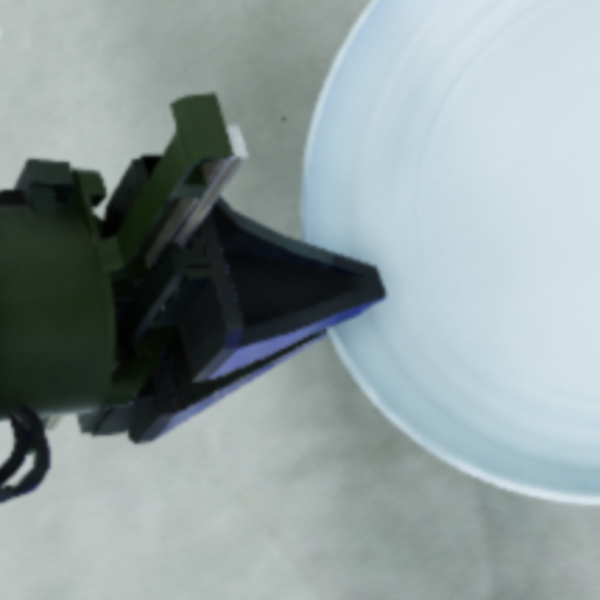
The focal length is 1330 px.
Tell me how much more distant the point at (280, 160) is than the blue plate at (593, 233).
Options: 16.1 cm | 7.5 cm | 34.6 cm

16.1 cm

The point at (500, 411) and the point at (104, 115): which one is nearer to the camera?
Options: the point at (500, 411) | the point at (104, 115)

the point at (500, 411)

50 cm: is the point at (182, 255) farther than that from the camera?
Options: Yes | No

No

